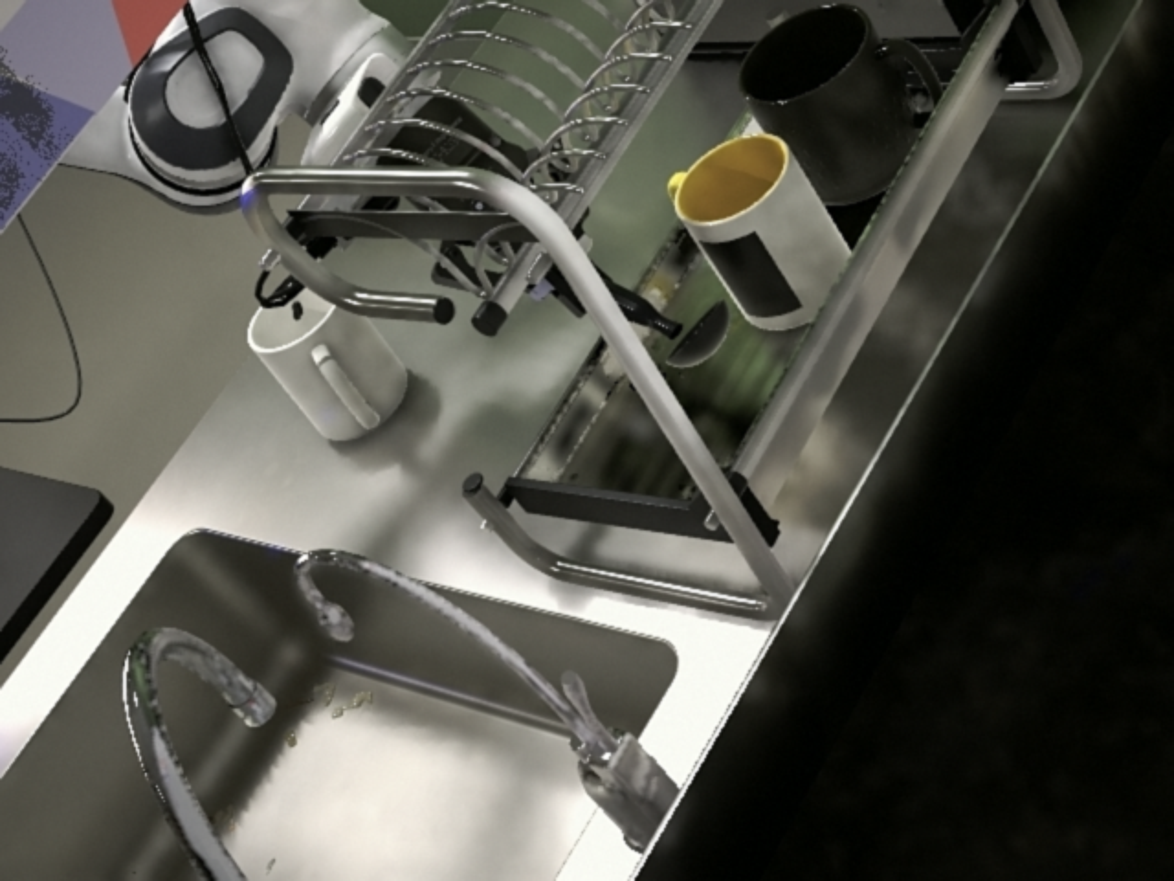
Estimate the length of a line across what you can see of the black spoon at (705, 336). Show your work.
Real size ≈ 4.9 cm
Opposite edges: (676, 366), (729, 313)
Apparent size = √((729 − 676)² + (366 − 313)²) = 75 px
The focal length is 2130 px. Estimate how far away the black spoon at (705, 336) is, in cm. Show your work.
Distance from the camera = focal length × real size ÷ apparent size = 2130 × 4.9 ÷ 75 = 139.2 cm
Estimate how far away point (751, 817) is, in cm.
117.0
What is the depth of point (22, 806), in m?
1.610
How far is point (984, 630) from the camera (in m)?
2.236
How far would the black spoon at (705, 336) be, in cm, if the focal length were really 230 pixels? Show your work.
Distance from the camera = focal length × real size ÷ apparent size = 230 × 4.9 ÷ 75 = 15.0 cm
